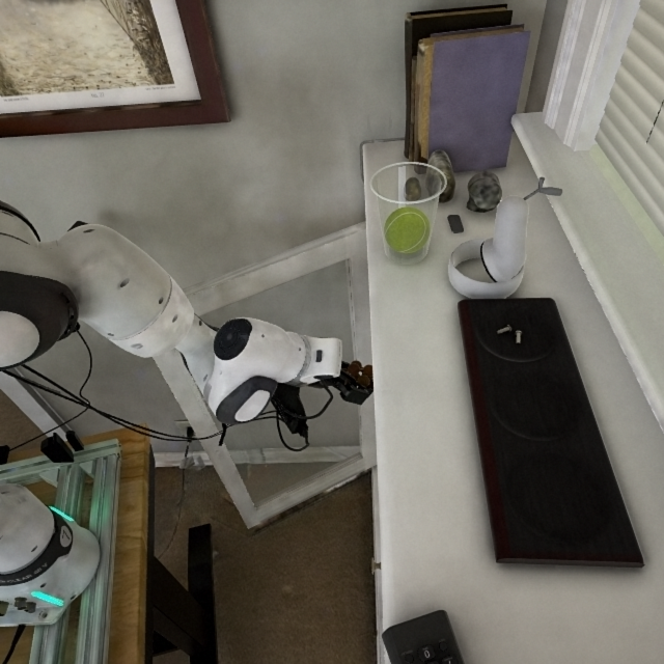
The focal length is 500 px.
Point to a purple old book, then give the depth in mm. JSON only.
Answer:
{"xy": [480, 71], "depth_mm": 711}

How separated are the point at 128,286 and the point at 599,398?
0.516 m

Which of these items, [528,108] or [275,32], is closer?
[275,32]

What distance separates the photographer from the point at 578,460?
45.7 cm

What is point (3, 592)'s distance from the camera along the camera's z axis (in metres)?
0.796

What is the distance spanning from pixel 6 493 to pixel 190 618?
0.681 metres

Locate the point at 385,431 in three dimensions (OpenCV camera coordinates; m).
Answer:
(0.055, 0.101, 0.510)

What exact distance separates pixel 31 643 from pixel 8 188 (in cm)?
84.4

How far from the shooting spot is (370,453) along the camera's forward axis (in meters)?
1.625

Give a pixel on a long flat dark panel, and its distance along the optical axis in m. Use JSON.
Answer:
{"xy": [533, 409], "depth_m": 0.509}

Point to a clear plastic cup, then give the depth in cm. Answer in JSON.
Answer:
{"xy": [405, 182], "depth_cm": 66.2}

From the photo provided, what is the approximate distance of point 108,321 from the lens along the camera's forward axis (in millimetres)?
564

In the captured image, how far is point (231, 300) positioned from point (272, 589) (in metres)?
1.043

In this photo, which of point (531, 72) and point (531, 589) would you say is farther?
point (531, 72)

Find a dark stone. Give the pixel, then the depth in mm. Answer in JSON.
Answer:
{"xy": [481, 190], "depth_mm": 707}

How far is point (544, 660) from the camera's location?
0.369 m

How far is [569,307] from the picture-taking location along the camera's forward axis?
1.978 feet

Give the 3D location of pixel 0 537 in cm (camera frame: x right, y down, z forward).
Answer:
(-45.3, 28.2, 68.3)

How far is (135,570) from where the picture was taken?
3.033 ft

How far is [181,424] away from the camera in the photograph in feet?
5.451

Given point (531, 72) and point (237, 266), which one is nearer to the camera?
point (531, 72)
